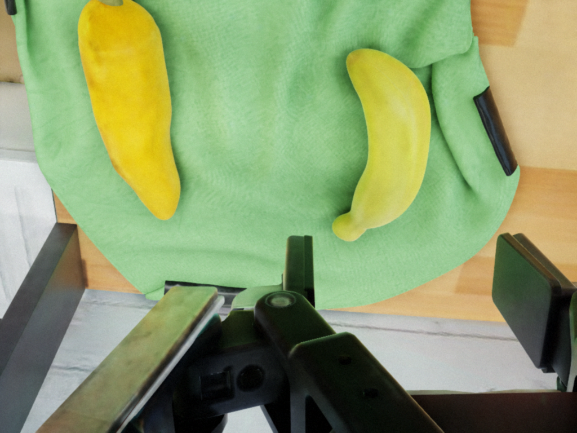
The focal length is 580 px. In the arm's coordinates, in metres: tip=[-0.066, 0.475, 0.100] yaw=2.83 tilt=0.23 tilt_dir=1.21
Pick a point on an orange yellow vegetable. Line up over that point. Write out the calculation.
Orange yellow vegetable: pixel (129, 74)
Where the gripper would land: (368, 115)
Offset right in the picture ~ -0.099 m
Offset up in the picture ~ 0.024 m
Picture right, in the arm's axes = (cos(yaw), sin(yaw)) = (cos(2.83), sin(2.83)) = (-0.952, 0.307)
Picture up, in the arm's axes = (-sin(yaw), cos(yaw)) = (-0.307, -0.952)
Move = offset right * picture right + offset up * picture up = -0.099 * (-0.952, 0.307) + 0.024 * (-0.307, -0.952) = (0.087, -0.053) m
New position = tip + move = (-0.066, 0.475) + (0.087, -0.053) = (0.021, 0.422) m
Distance to move = sqrt(0.087**2 + (-0.053)**2) = 0.102 m
Lined up already (within 0.02 m)? 0.102 >= 0.02, so no
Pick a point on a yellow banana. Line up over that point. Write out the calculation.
Yellow banana: pixel (376, 195)
Where the gripper would land: (368, 115)
Offset right in the picture ~ 0.005 m
Offset up in the picture ~ -0.038 m
Picture right, in the arm's axes = (cos(yaw), sin(yaw)) = (cos(2.83), sin(2.83)) = (-0.952, 0.307)
Picture up, in the arm's axes = (-sin(yaw), cos(yaw)) = (-0.307, -0.952)
Move = offset right * picture right + offset up * picture up = 0.005 * (-0.952, 0.307) + (-0.038) * (-0.307, -0.952) = (0.007, 0.038) m
New position = tip + move = (-0.066, 0.475) + (0.007, 0.038) = (-0.059, 0.513) m
Distance to move = sqrt(0.007**2 + 0.038**2) = 0.039 m
Lined up already (within 0.02 m)? 0.039 >= 0.02, so no
